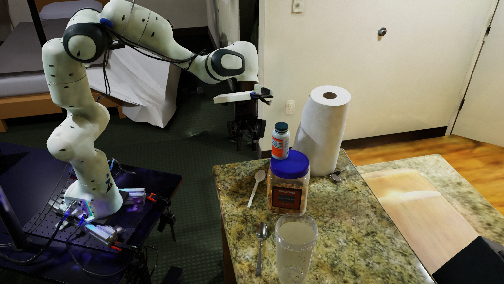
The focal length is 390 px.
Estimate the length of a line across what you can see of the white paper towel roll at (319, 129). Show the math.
Physical size ≈ 14.9 cm
Opposite edges: (299, 125), (342, 135)
Apparent size = sqrt((342 - 299)^2 + (135 - 125)^2) = 44 px
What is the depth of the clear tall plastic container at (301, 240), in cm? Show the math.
Physical size ≈ 8.8 cm
Opposite edges: (276, 248), (313, 248)
Apparent size = 313 - 276 = 37 px
Distance = focal length * physical size / apparent size = 390 * 8.8 / 37 = 92.8 cm
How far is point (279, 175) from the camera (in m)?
1.09
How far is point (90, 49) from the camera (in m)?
1.00
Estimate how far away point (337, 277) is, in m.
1.00
